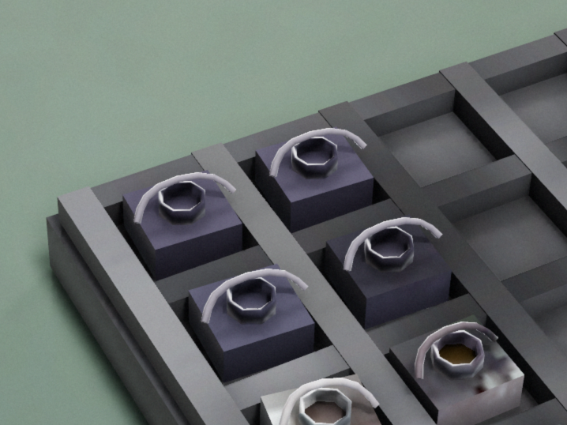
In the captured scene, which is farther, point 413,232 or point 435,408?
point 413,232

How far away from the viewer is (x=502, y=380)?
1.785 ft

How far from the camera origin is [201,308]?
0.56 metres

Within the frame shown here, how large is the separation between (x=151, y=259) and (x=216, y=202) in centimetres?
2.7

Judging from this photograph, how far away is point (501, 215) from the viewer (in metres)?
0.61

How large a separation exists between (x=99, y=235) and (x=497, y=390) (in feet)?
0.42

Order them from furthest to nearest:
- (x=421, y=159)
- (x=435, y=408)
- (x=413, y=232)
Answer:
(x=421, y=159) > (x=413, y=232) > (x=435, y=408)

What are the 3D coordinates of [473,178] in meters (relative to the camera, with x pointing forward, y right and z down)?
(0.609, 0.059, -0.010)

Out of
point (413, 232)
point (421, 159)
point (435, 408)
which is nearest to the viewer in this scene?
point (435, 408)

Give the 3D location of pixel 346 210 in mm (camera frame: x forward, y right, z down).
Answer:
(608, 19, -1)

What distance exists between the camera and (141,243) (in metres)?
0.59

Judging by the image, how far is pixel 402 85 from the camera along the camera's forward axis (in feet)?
2.10

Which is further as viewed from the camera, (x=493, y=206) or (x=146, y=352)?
(x=493, y=206)

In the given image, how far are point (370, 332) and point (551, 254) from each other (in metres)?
0.07

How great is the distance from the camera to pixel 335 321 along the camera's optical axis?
0.56 metres

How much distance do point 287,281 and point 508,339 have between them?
2.59 inches

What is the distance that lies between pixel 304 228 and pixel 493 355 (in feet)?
0.27

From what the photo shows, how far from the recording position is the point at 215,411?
538mm

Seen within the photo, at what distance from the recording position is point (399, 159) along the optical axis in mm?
629

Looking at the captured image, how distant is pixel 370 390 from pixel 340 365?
0.01m

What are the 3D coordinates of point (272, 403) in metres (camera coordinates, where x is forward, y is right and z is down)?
(0.536, -0.003, 0.052)

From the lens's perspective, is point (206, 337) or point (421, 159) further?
point (421, 159)

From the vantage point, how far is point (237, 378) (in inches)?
22.03
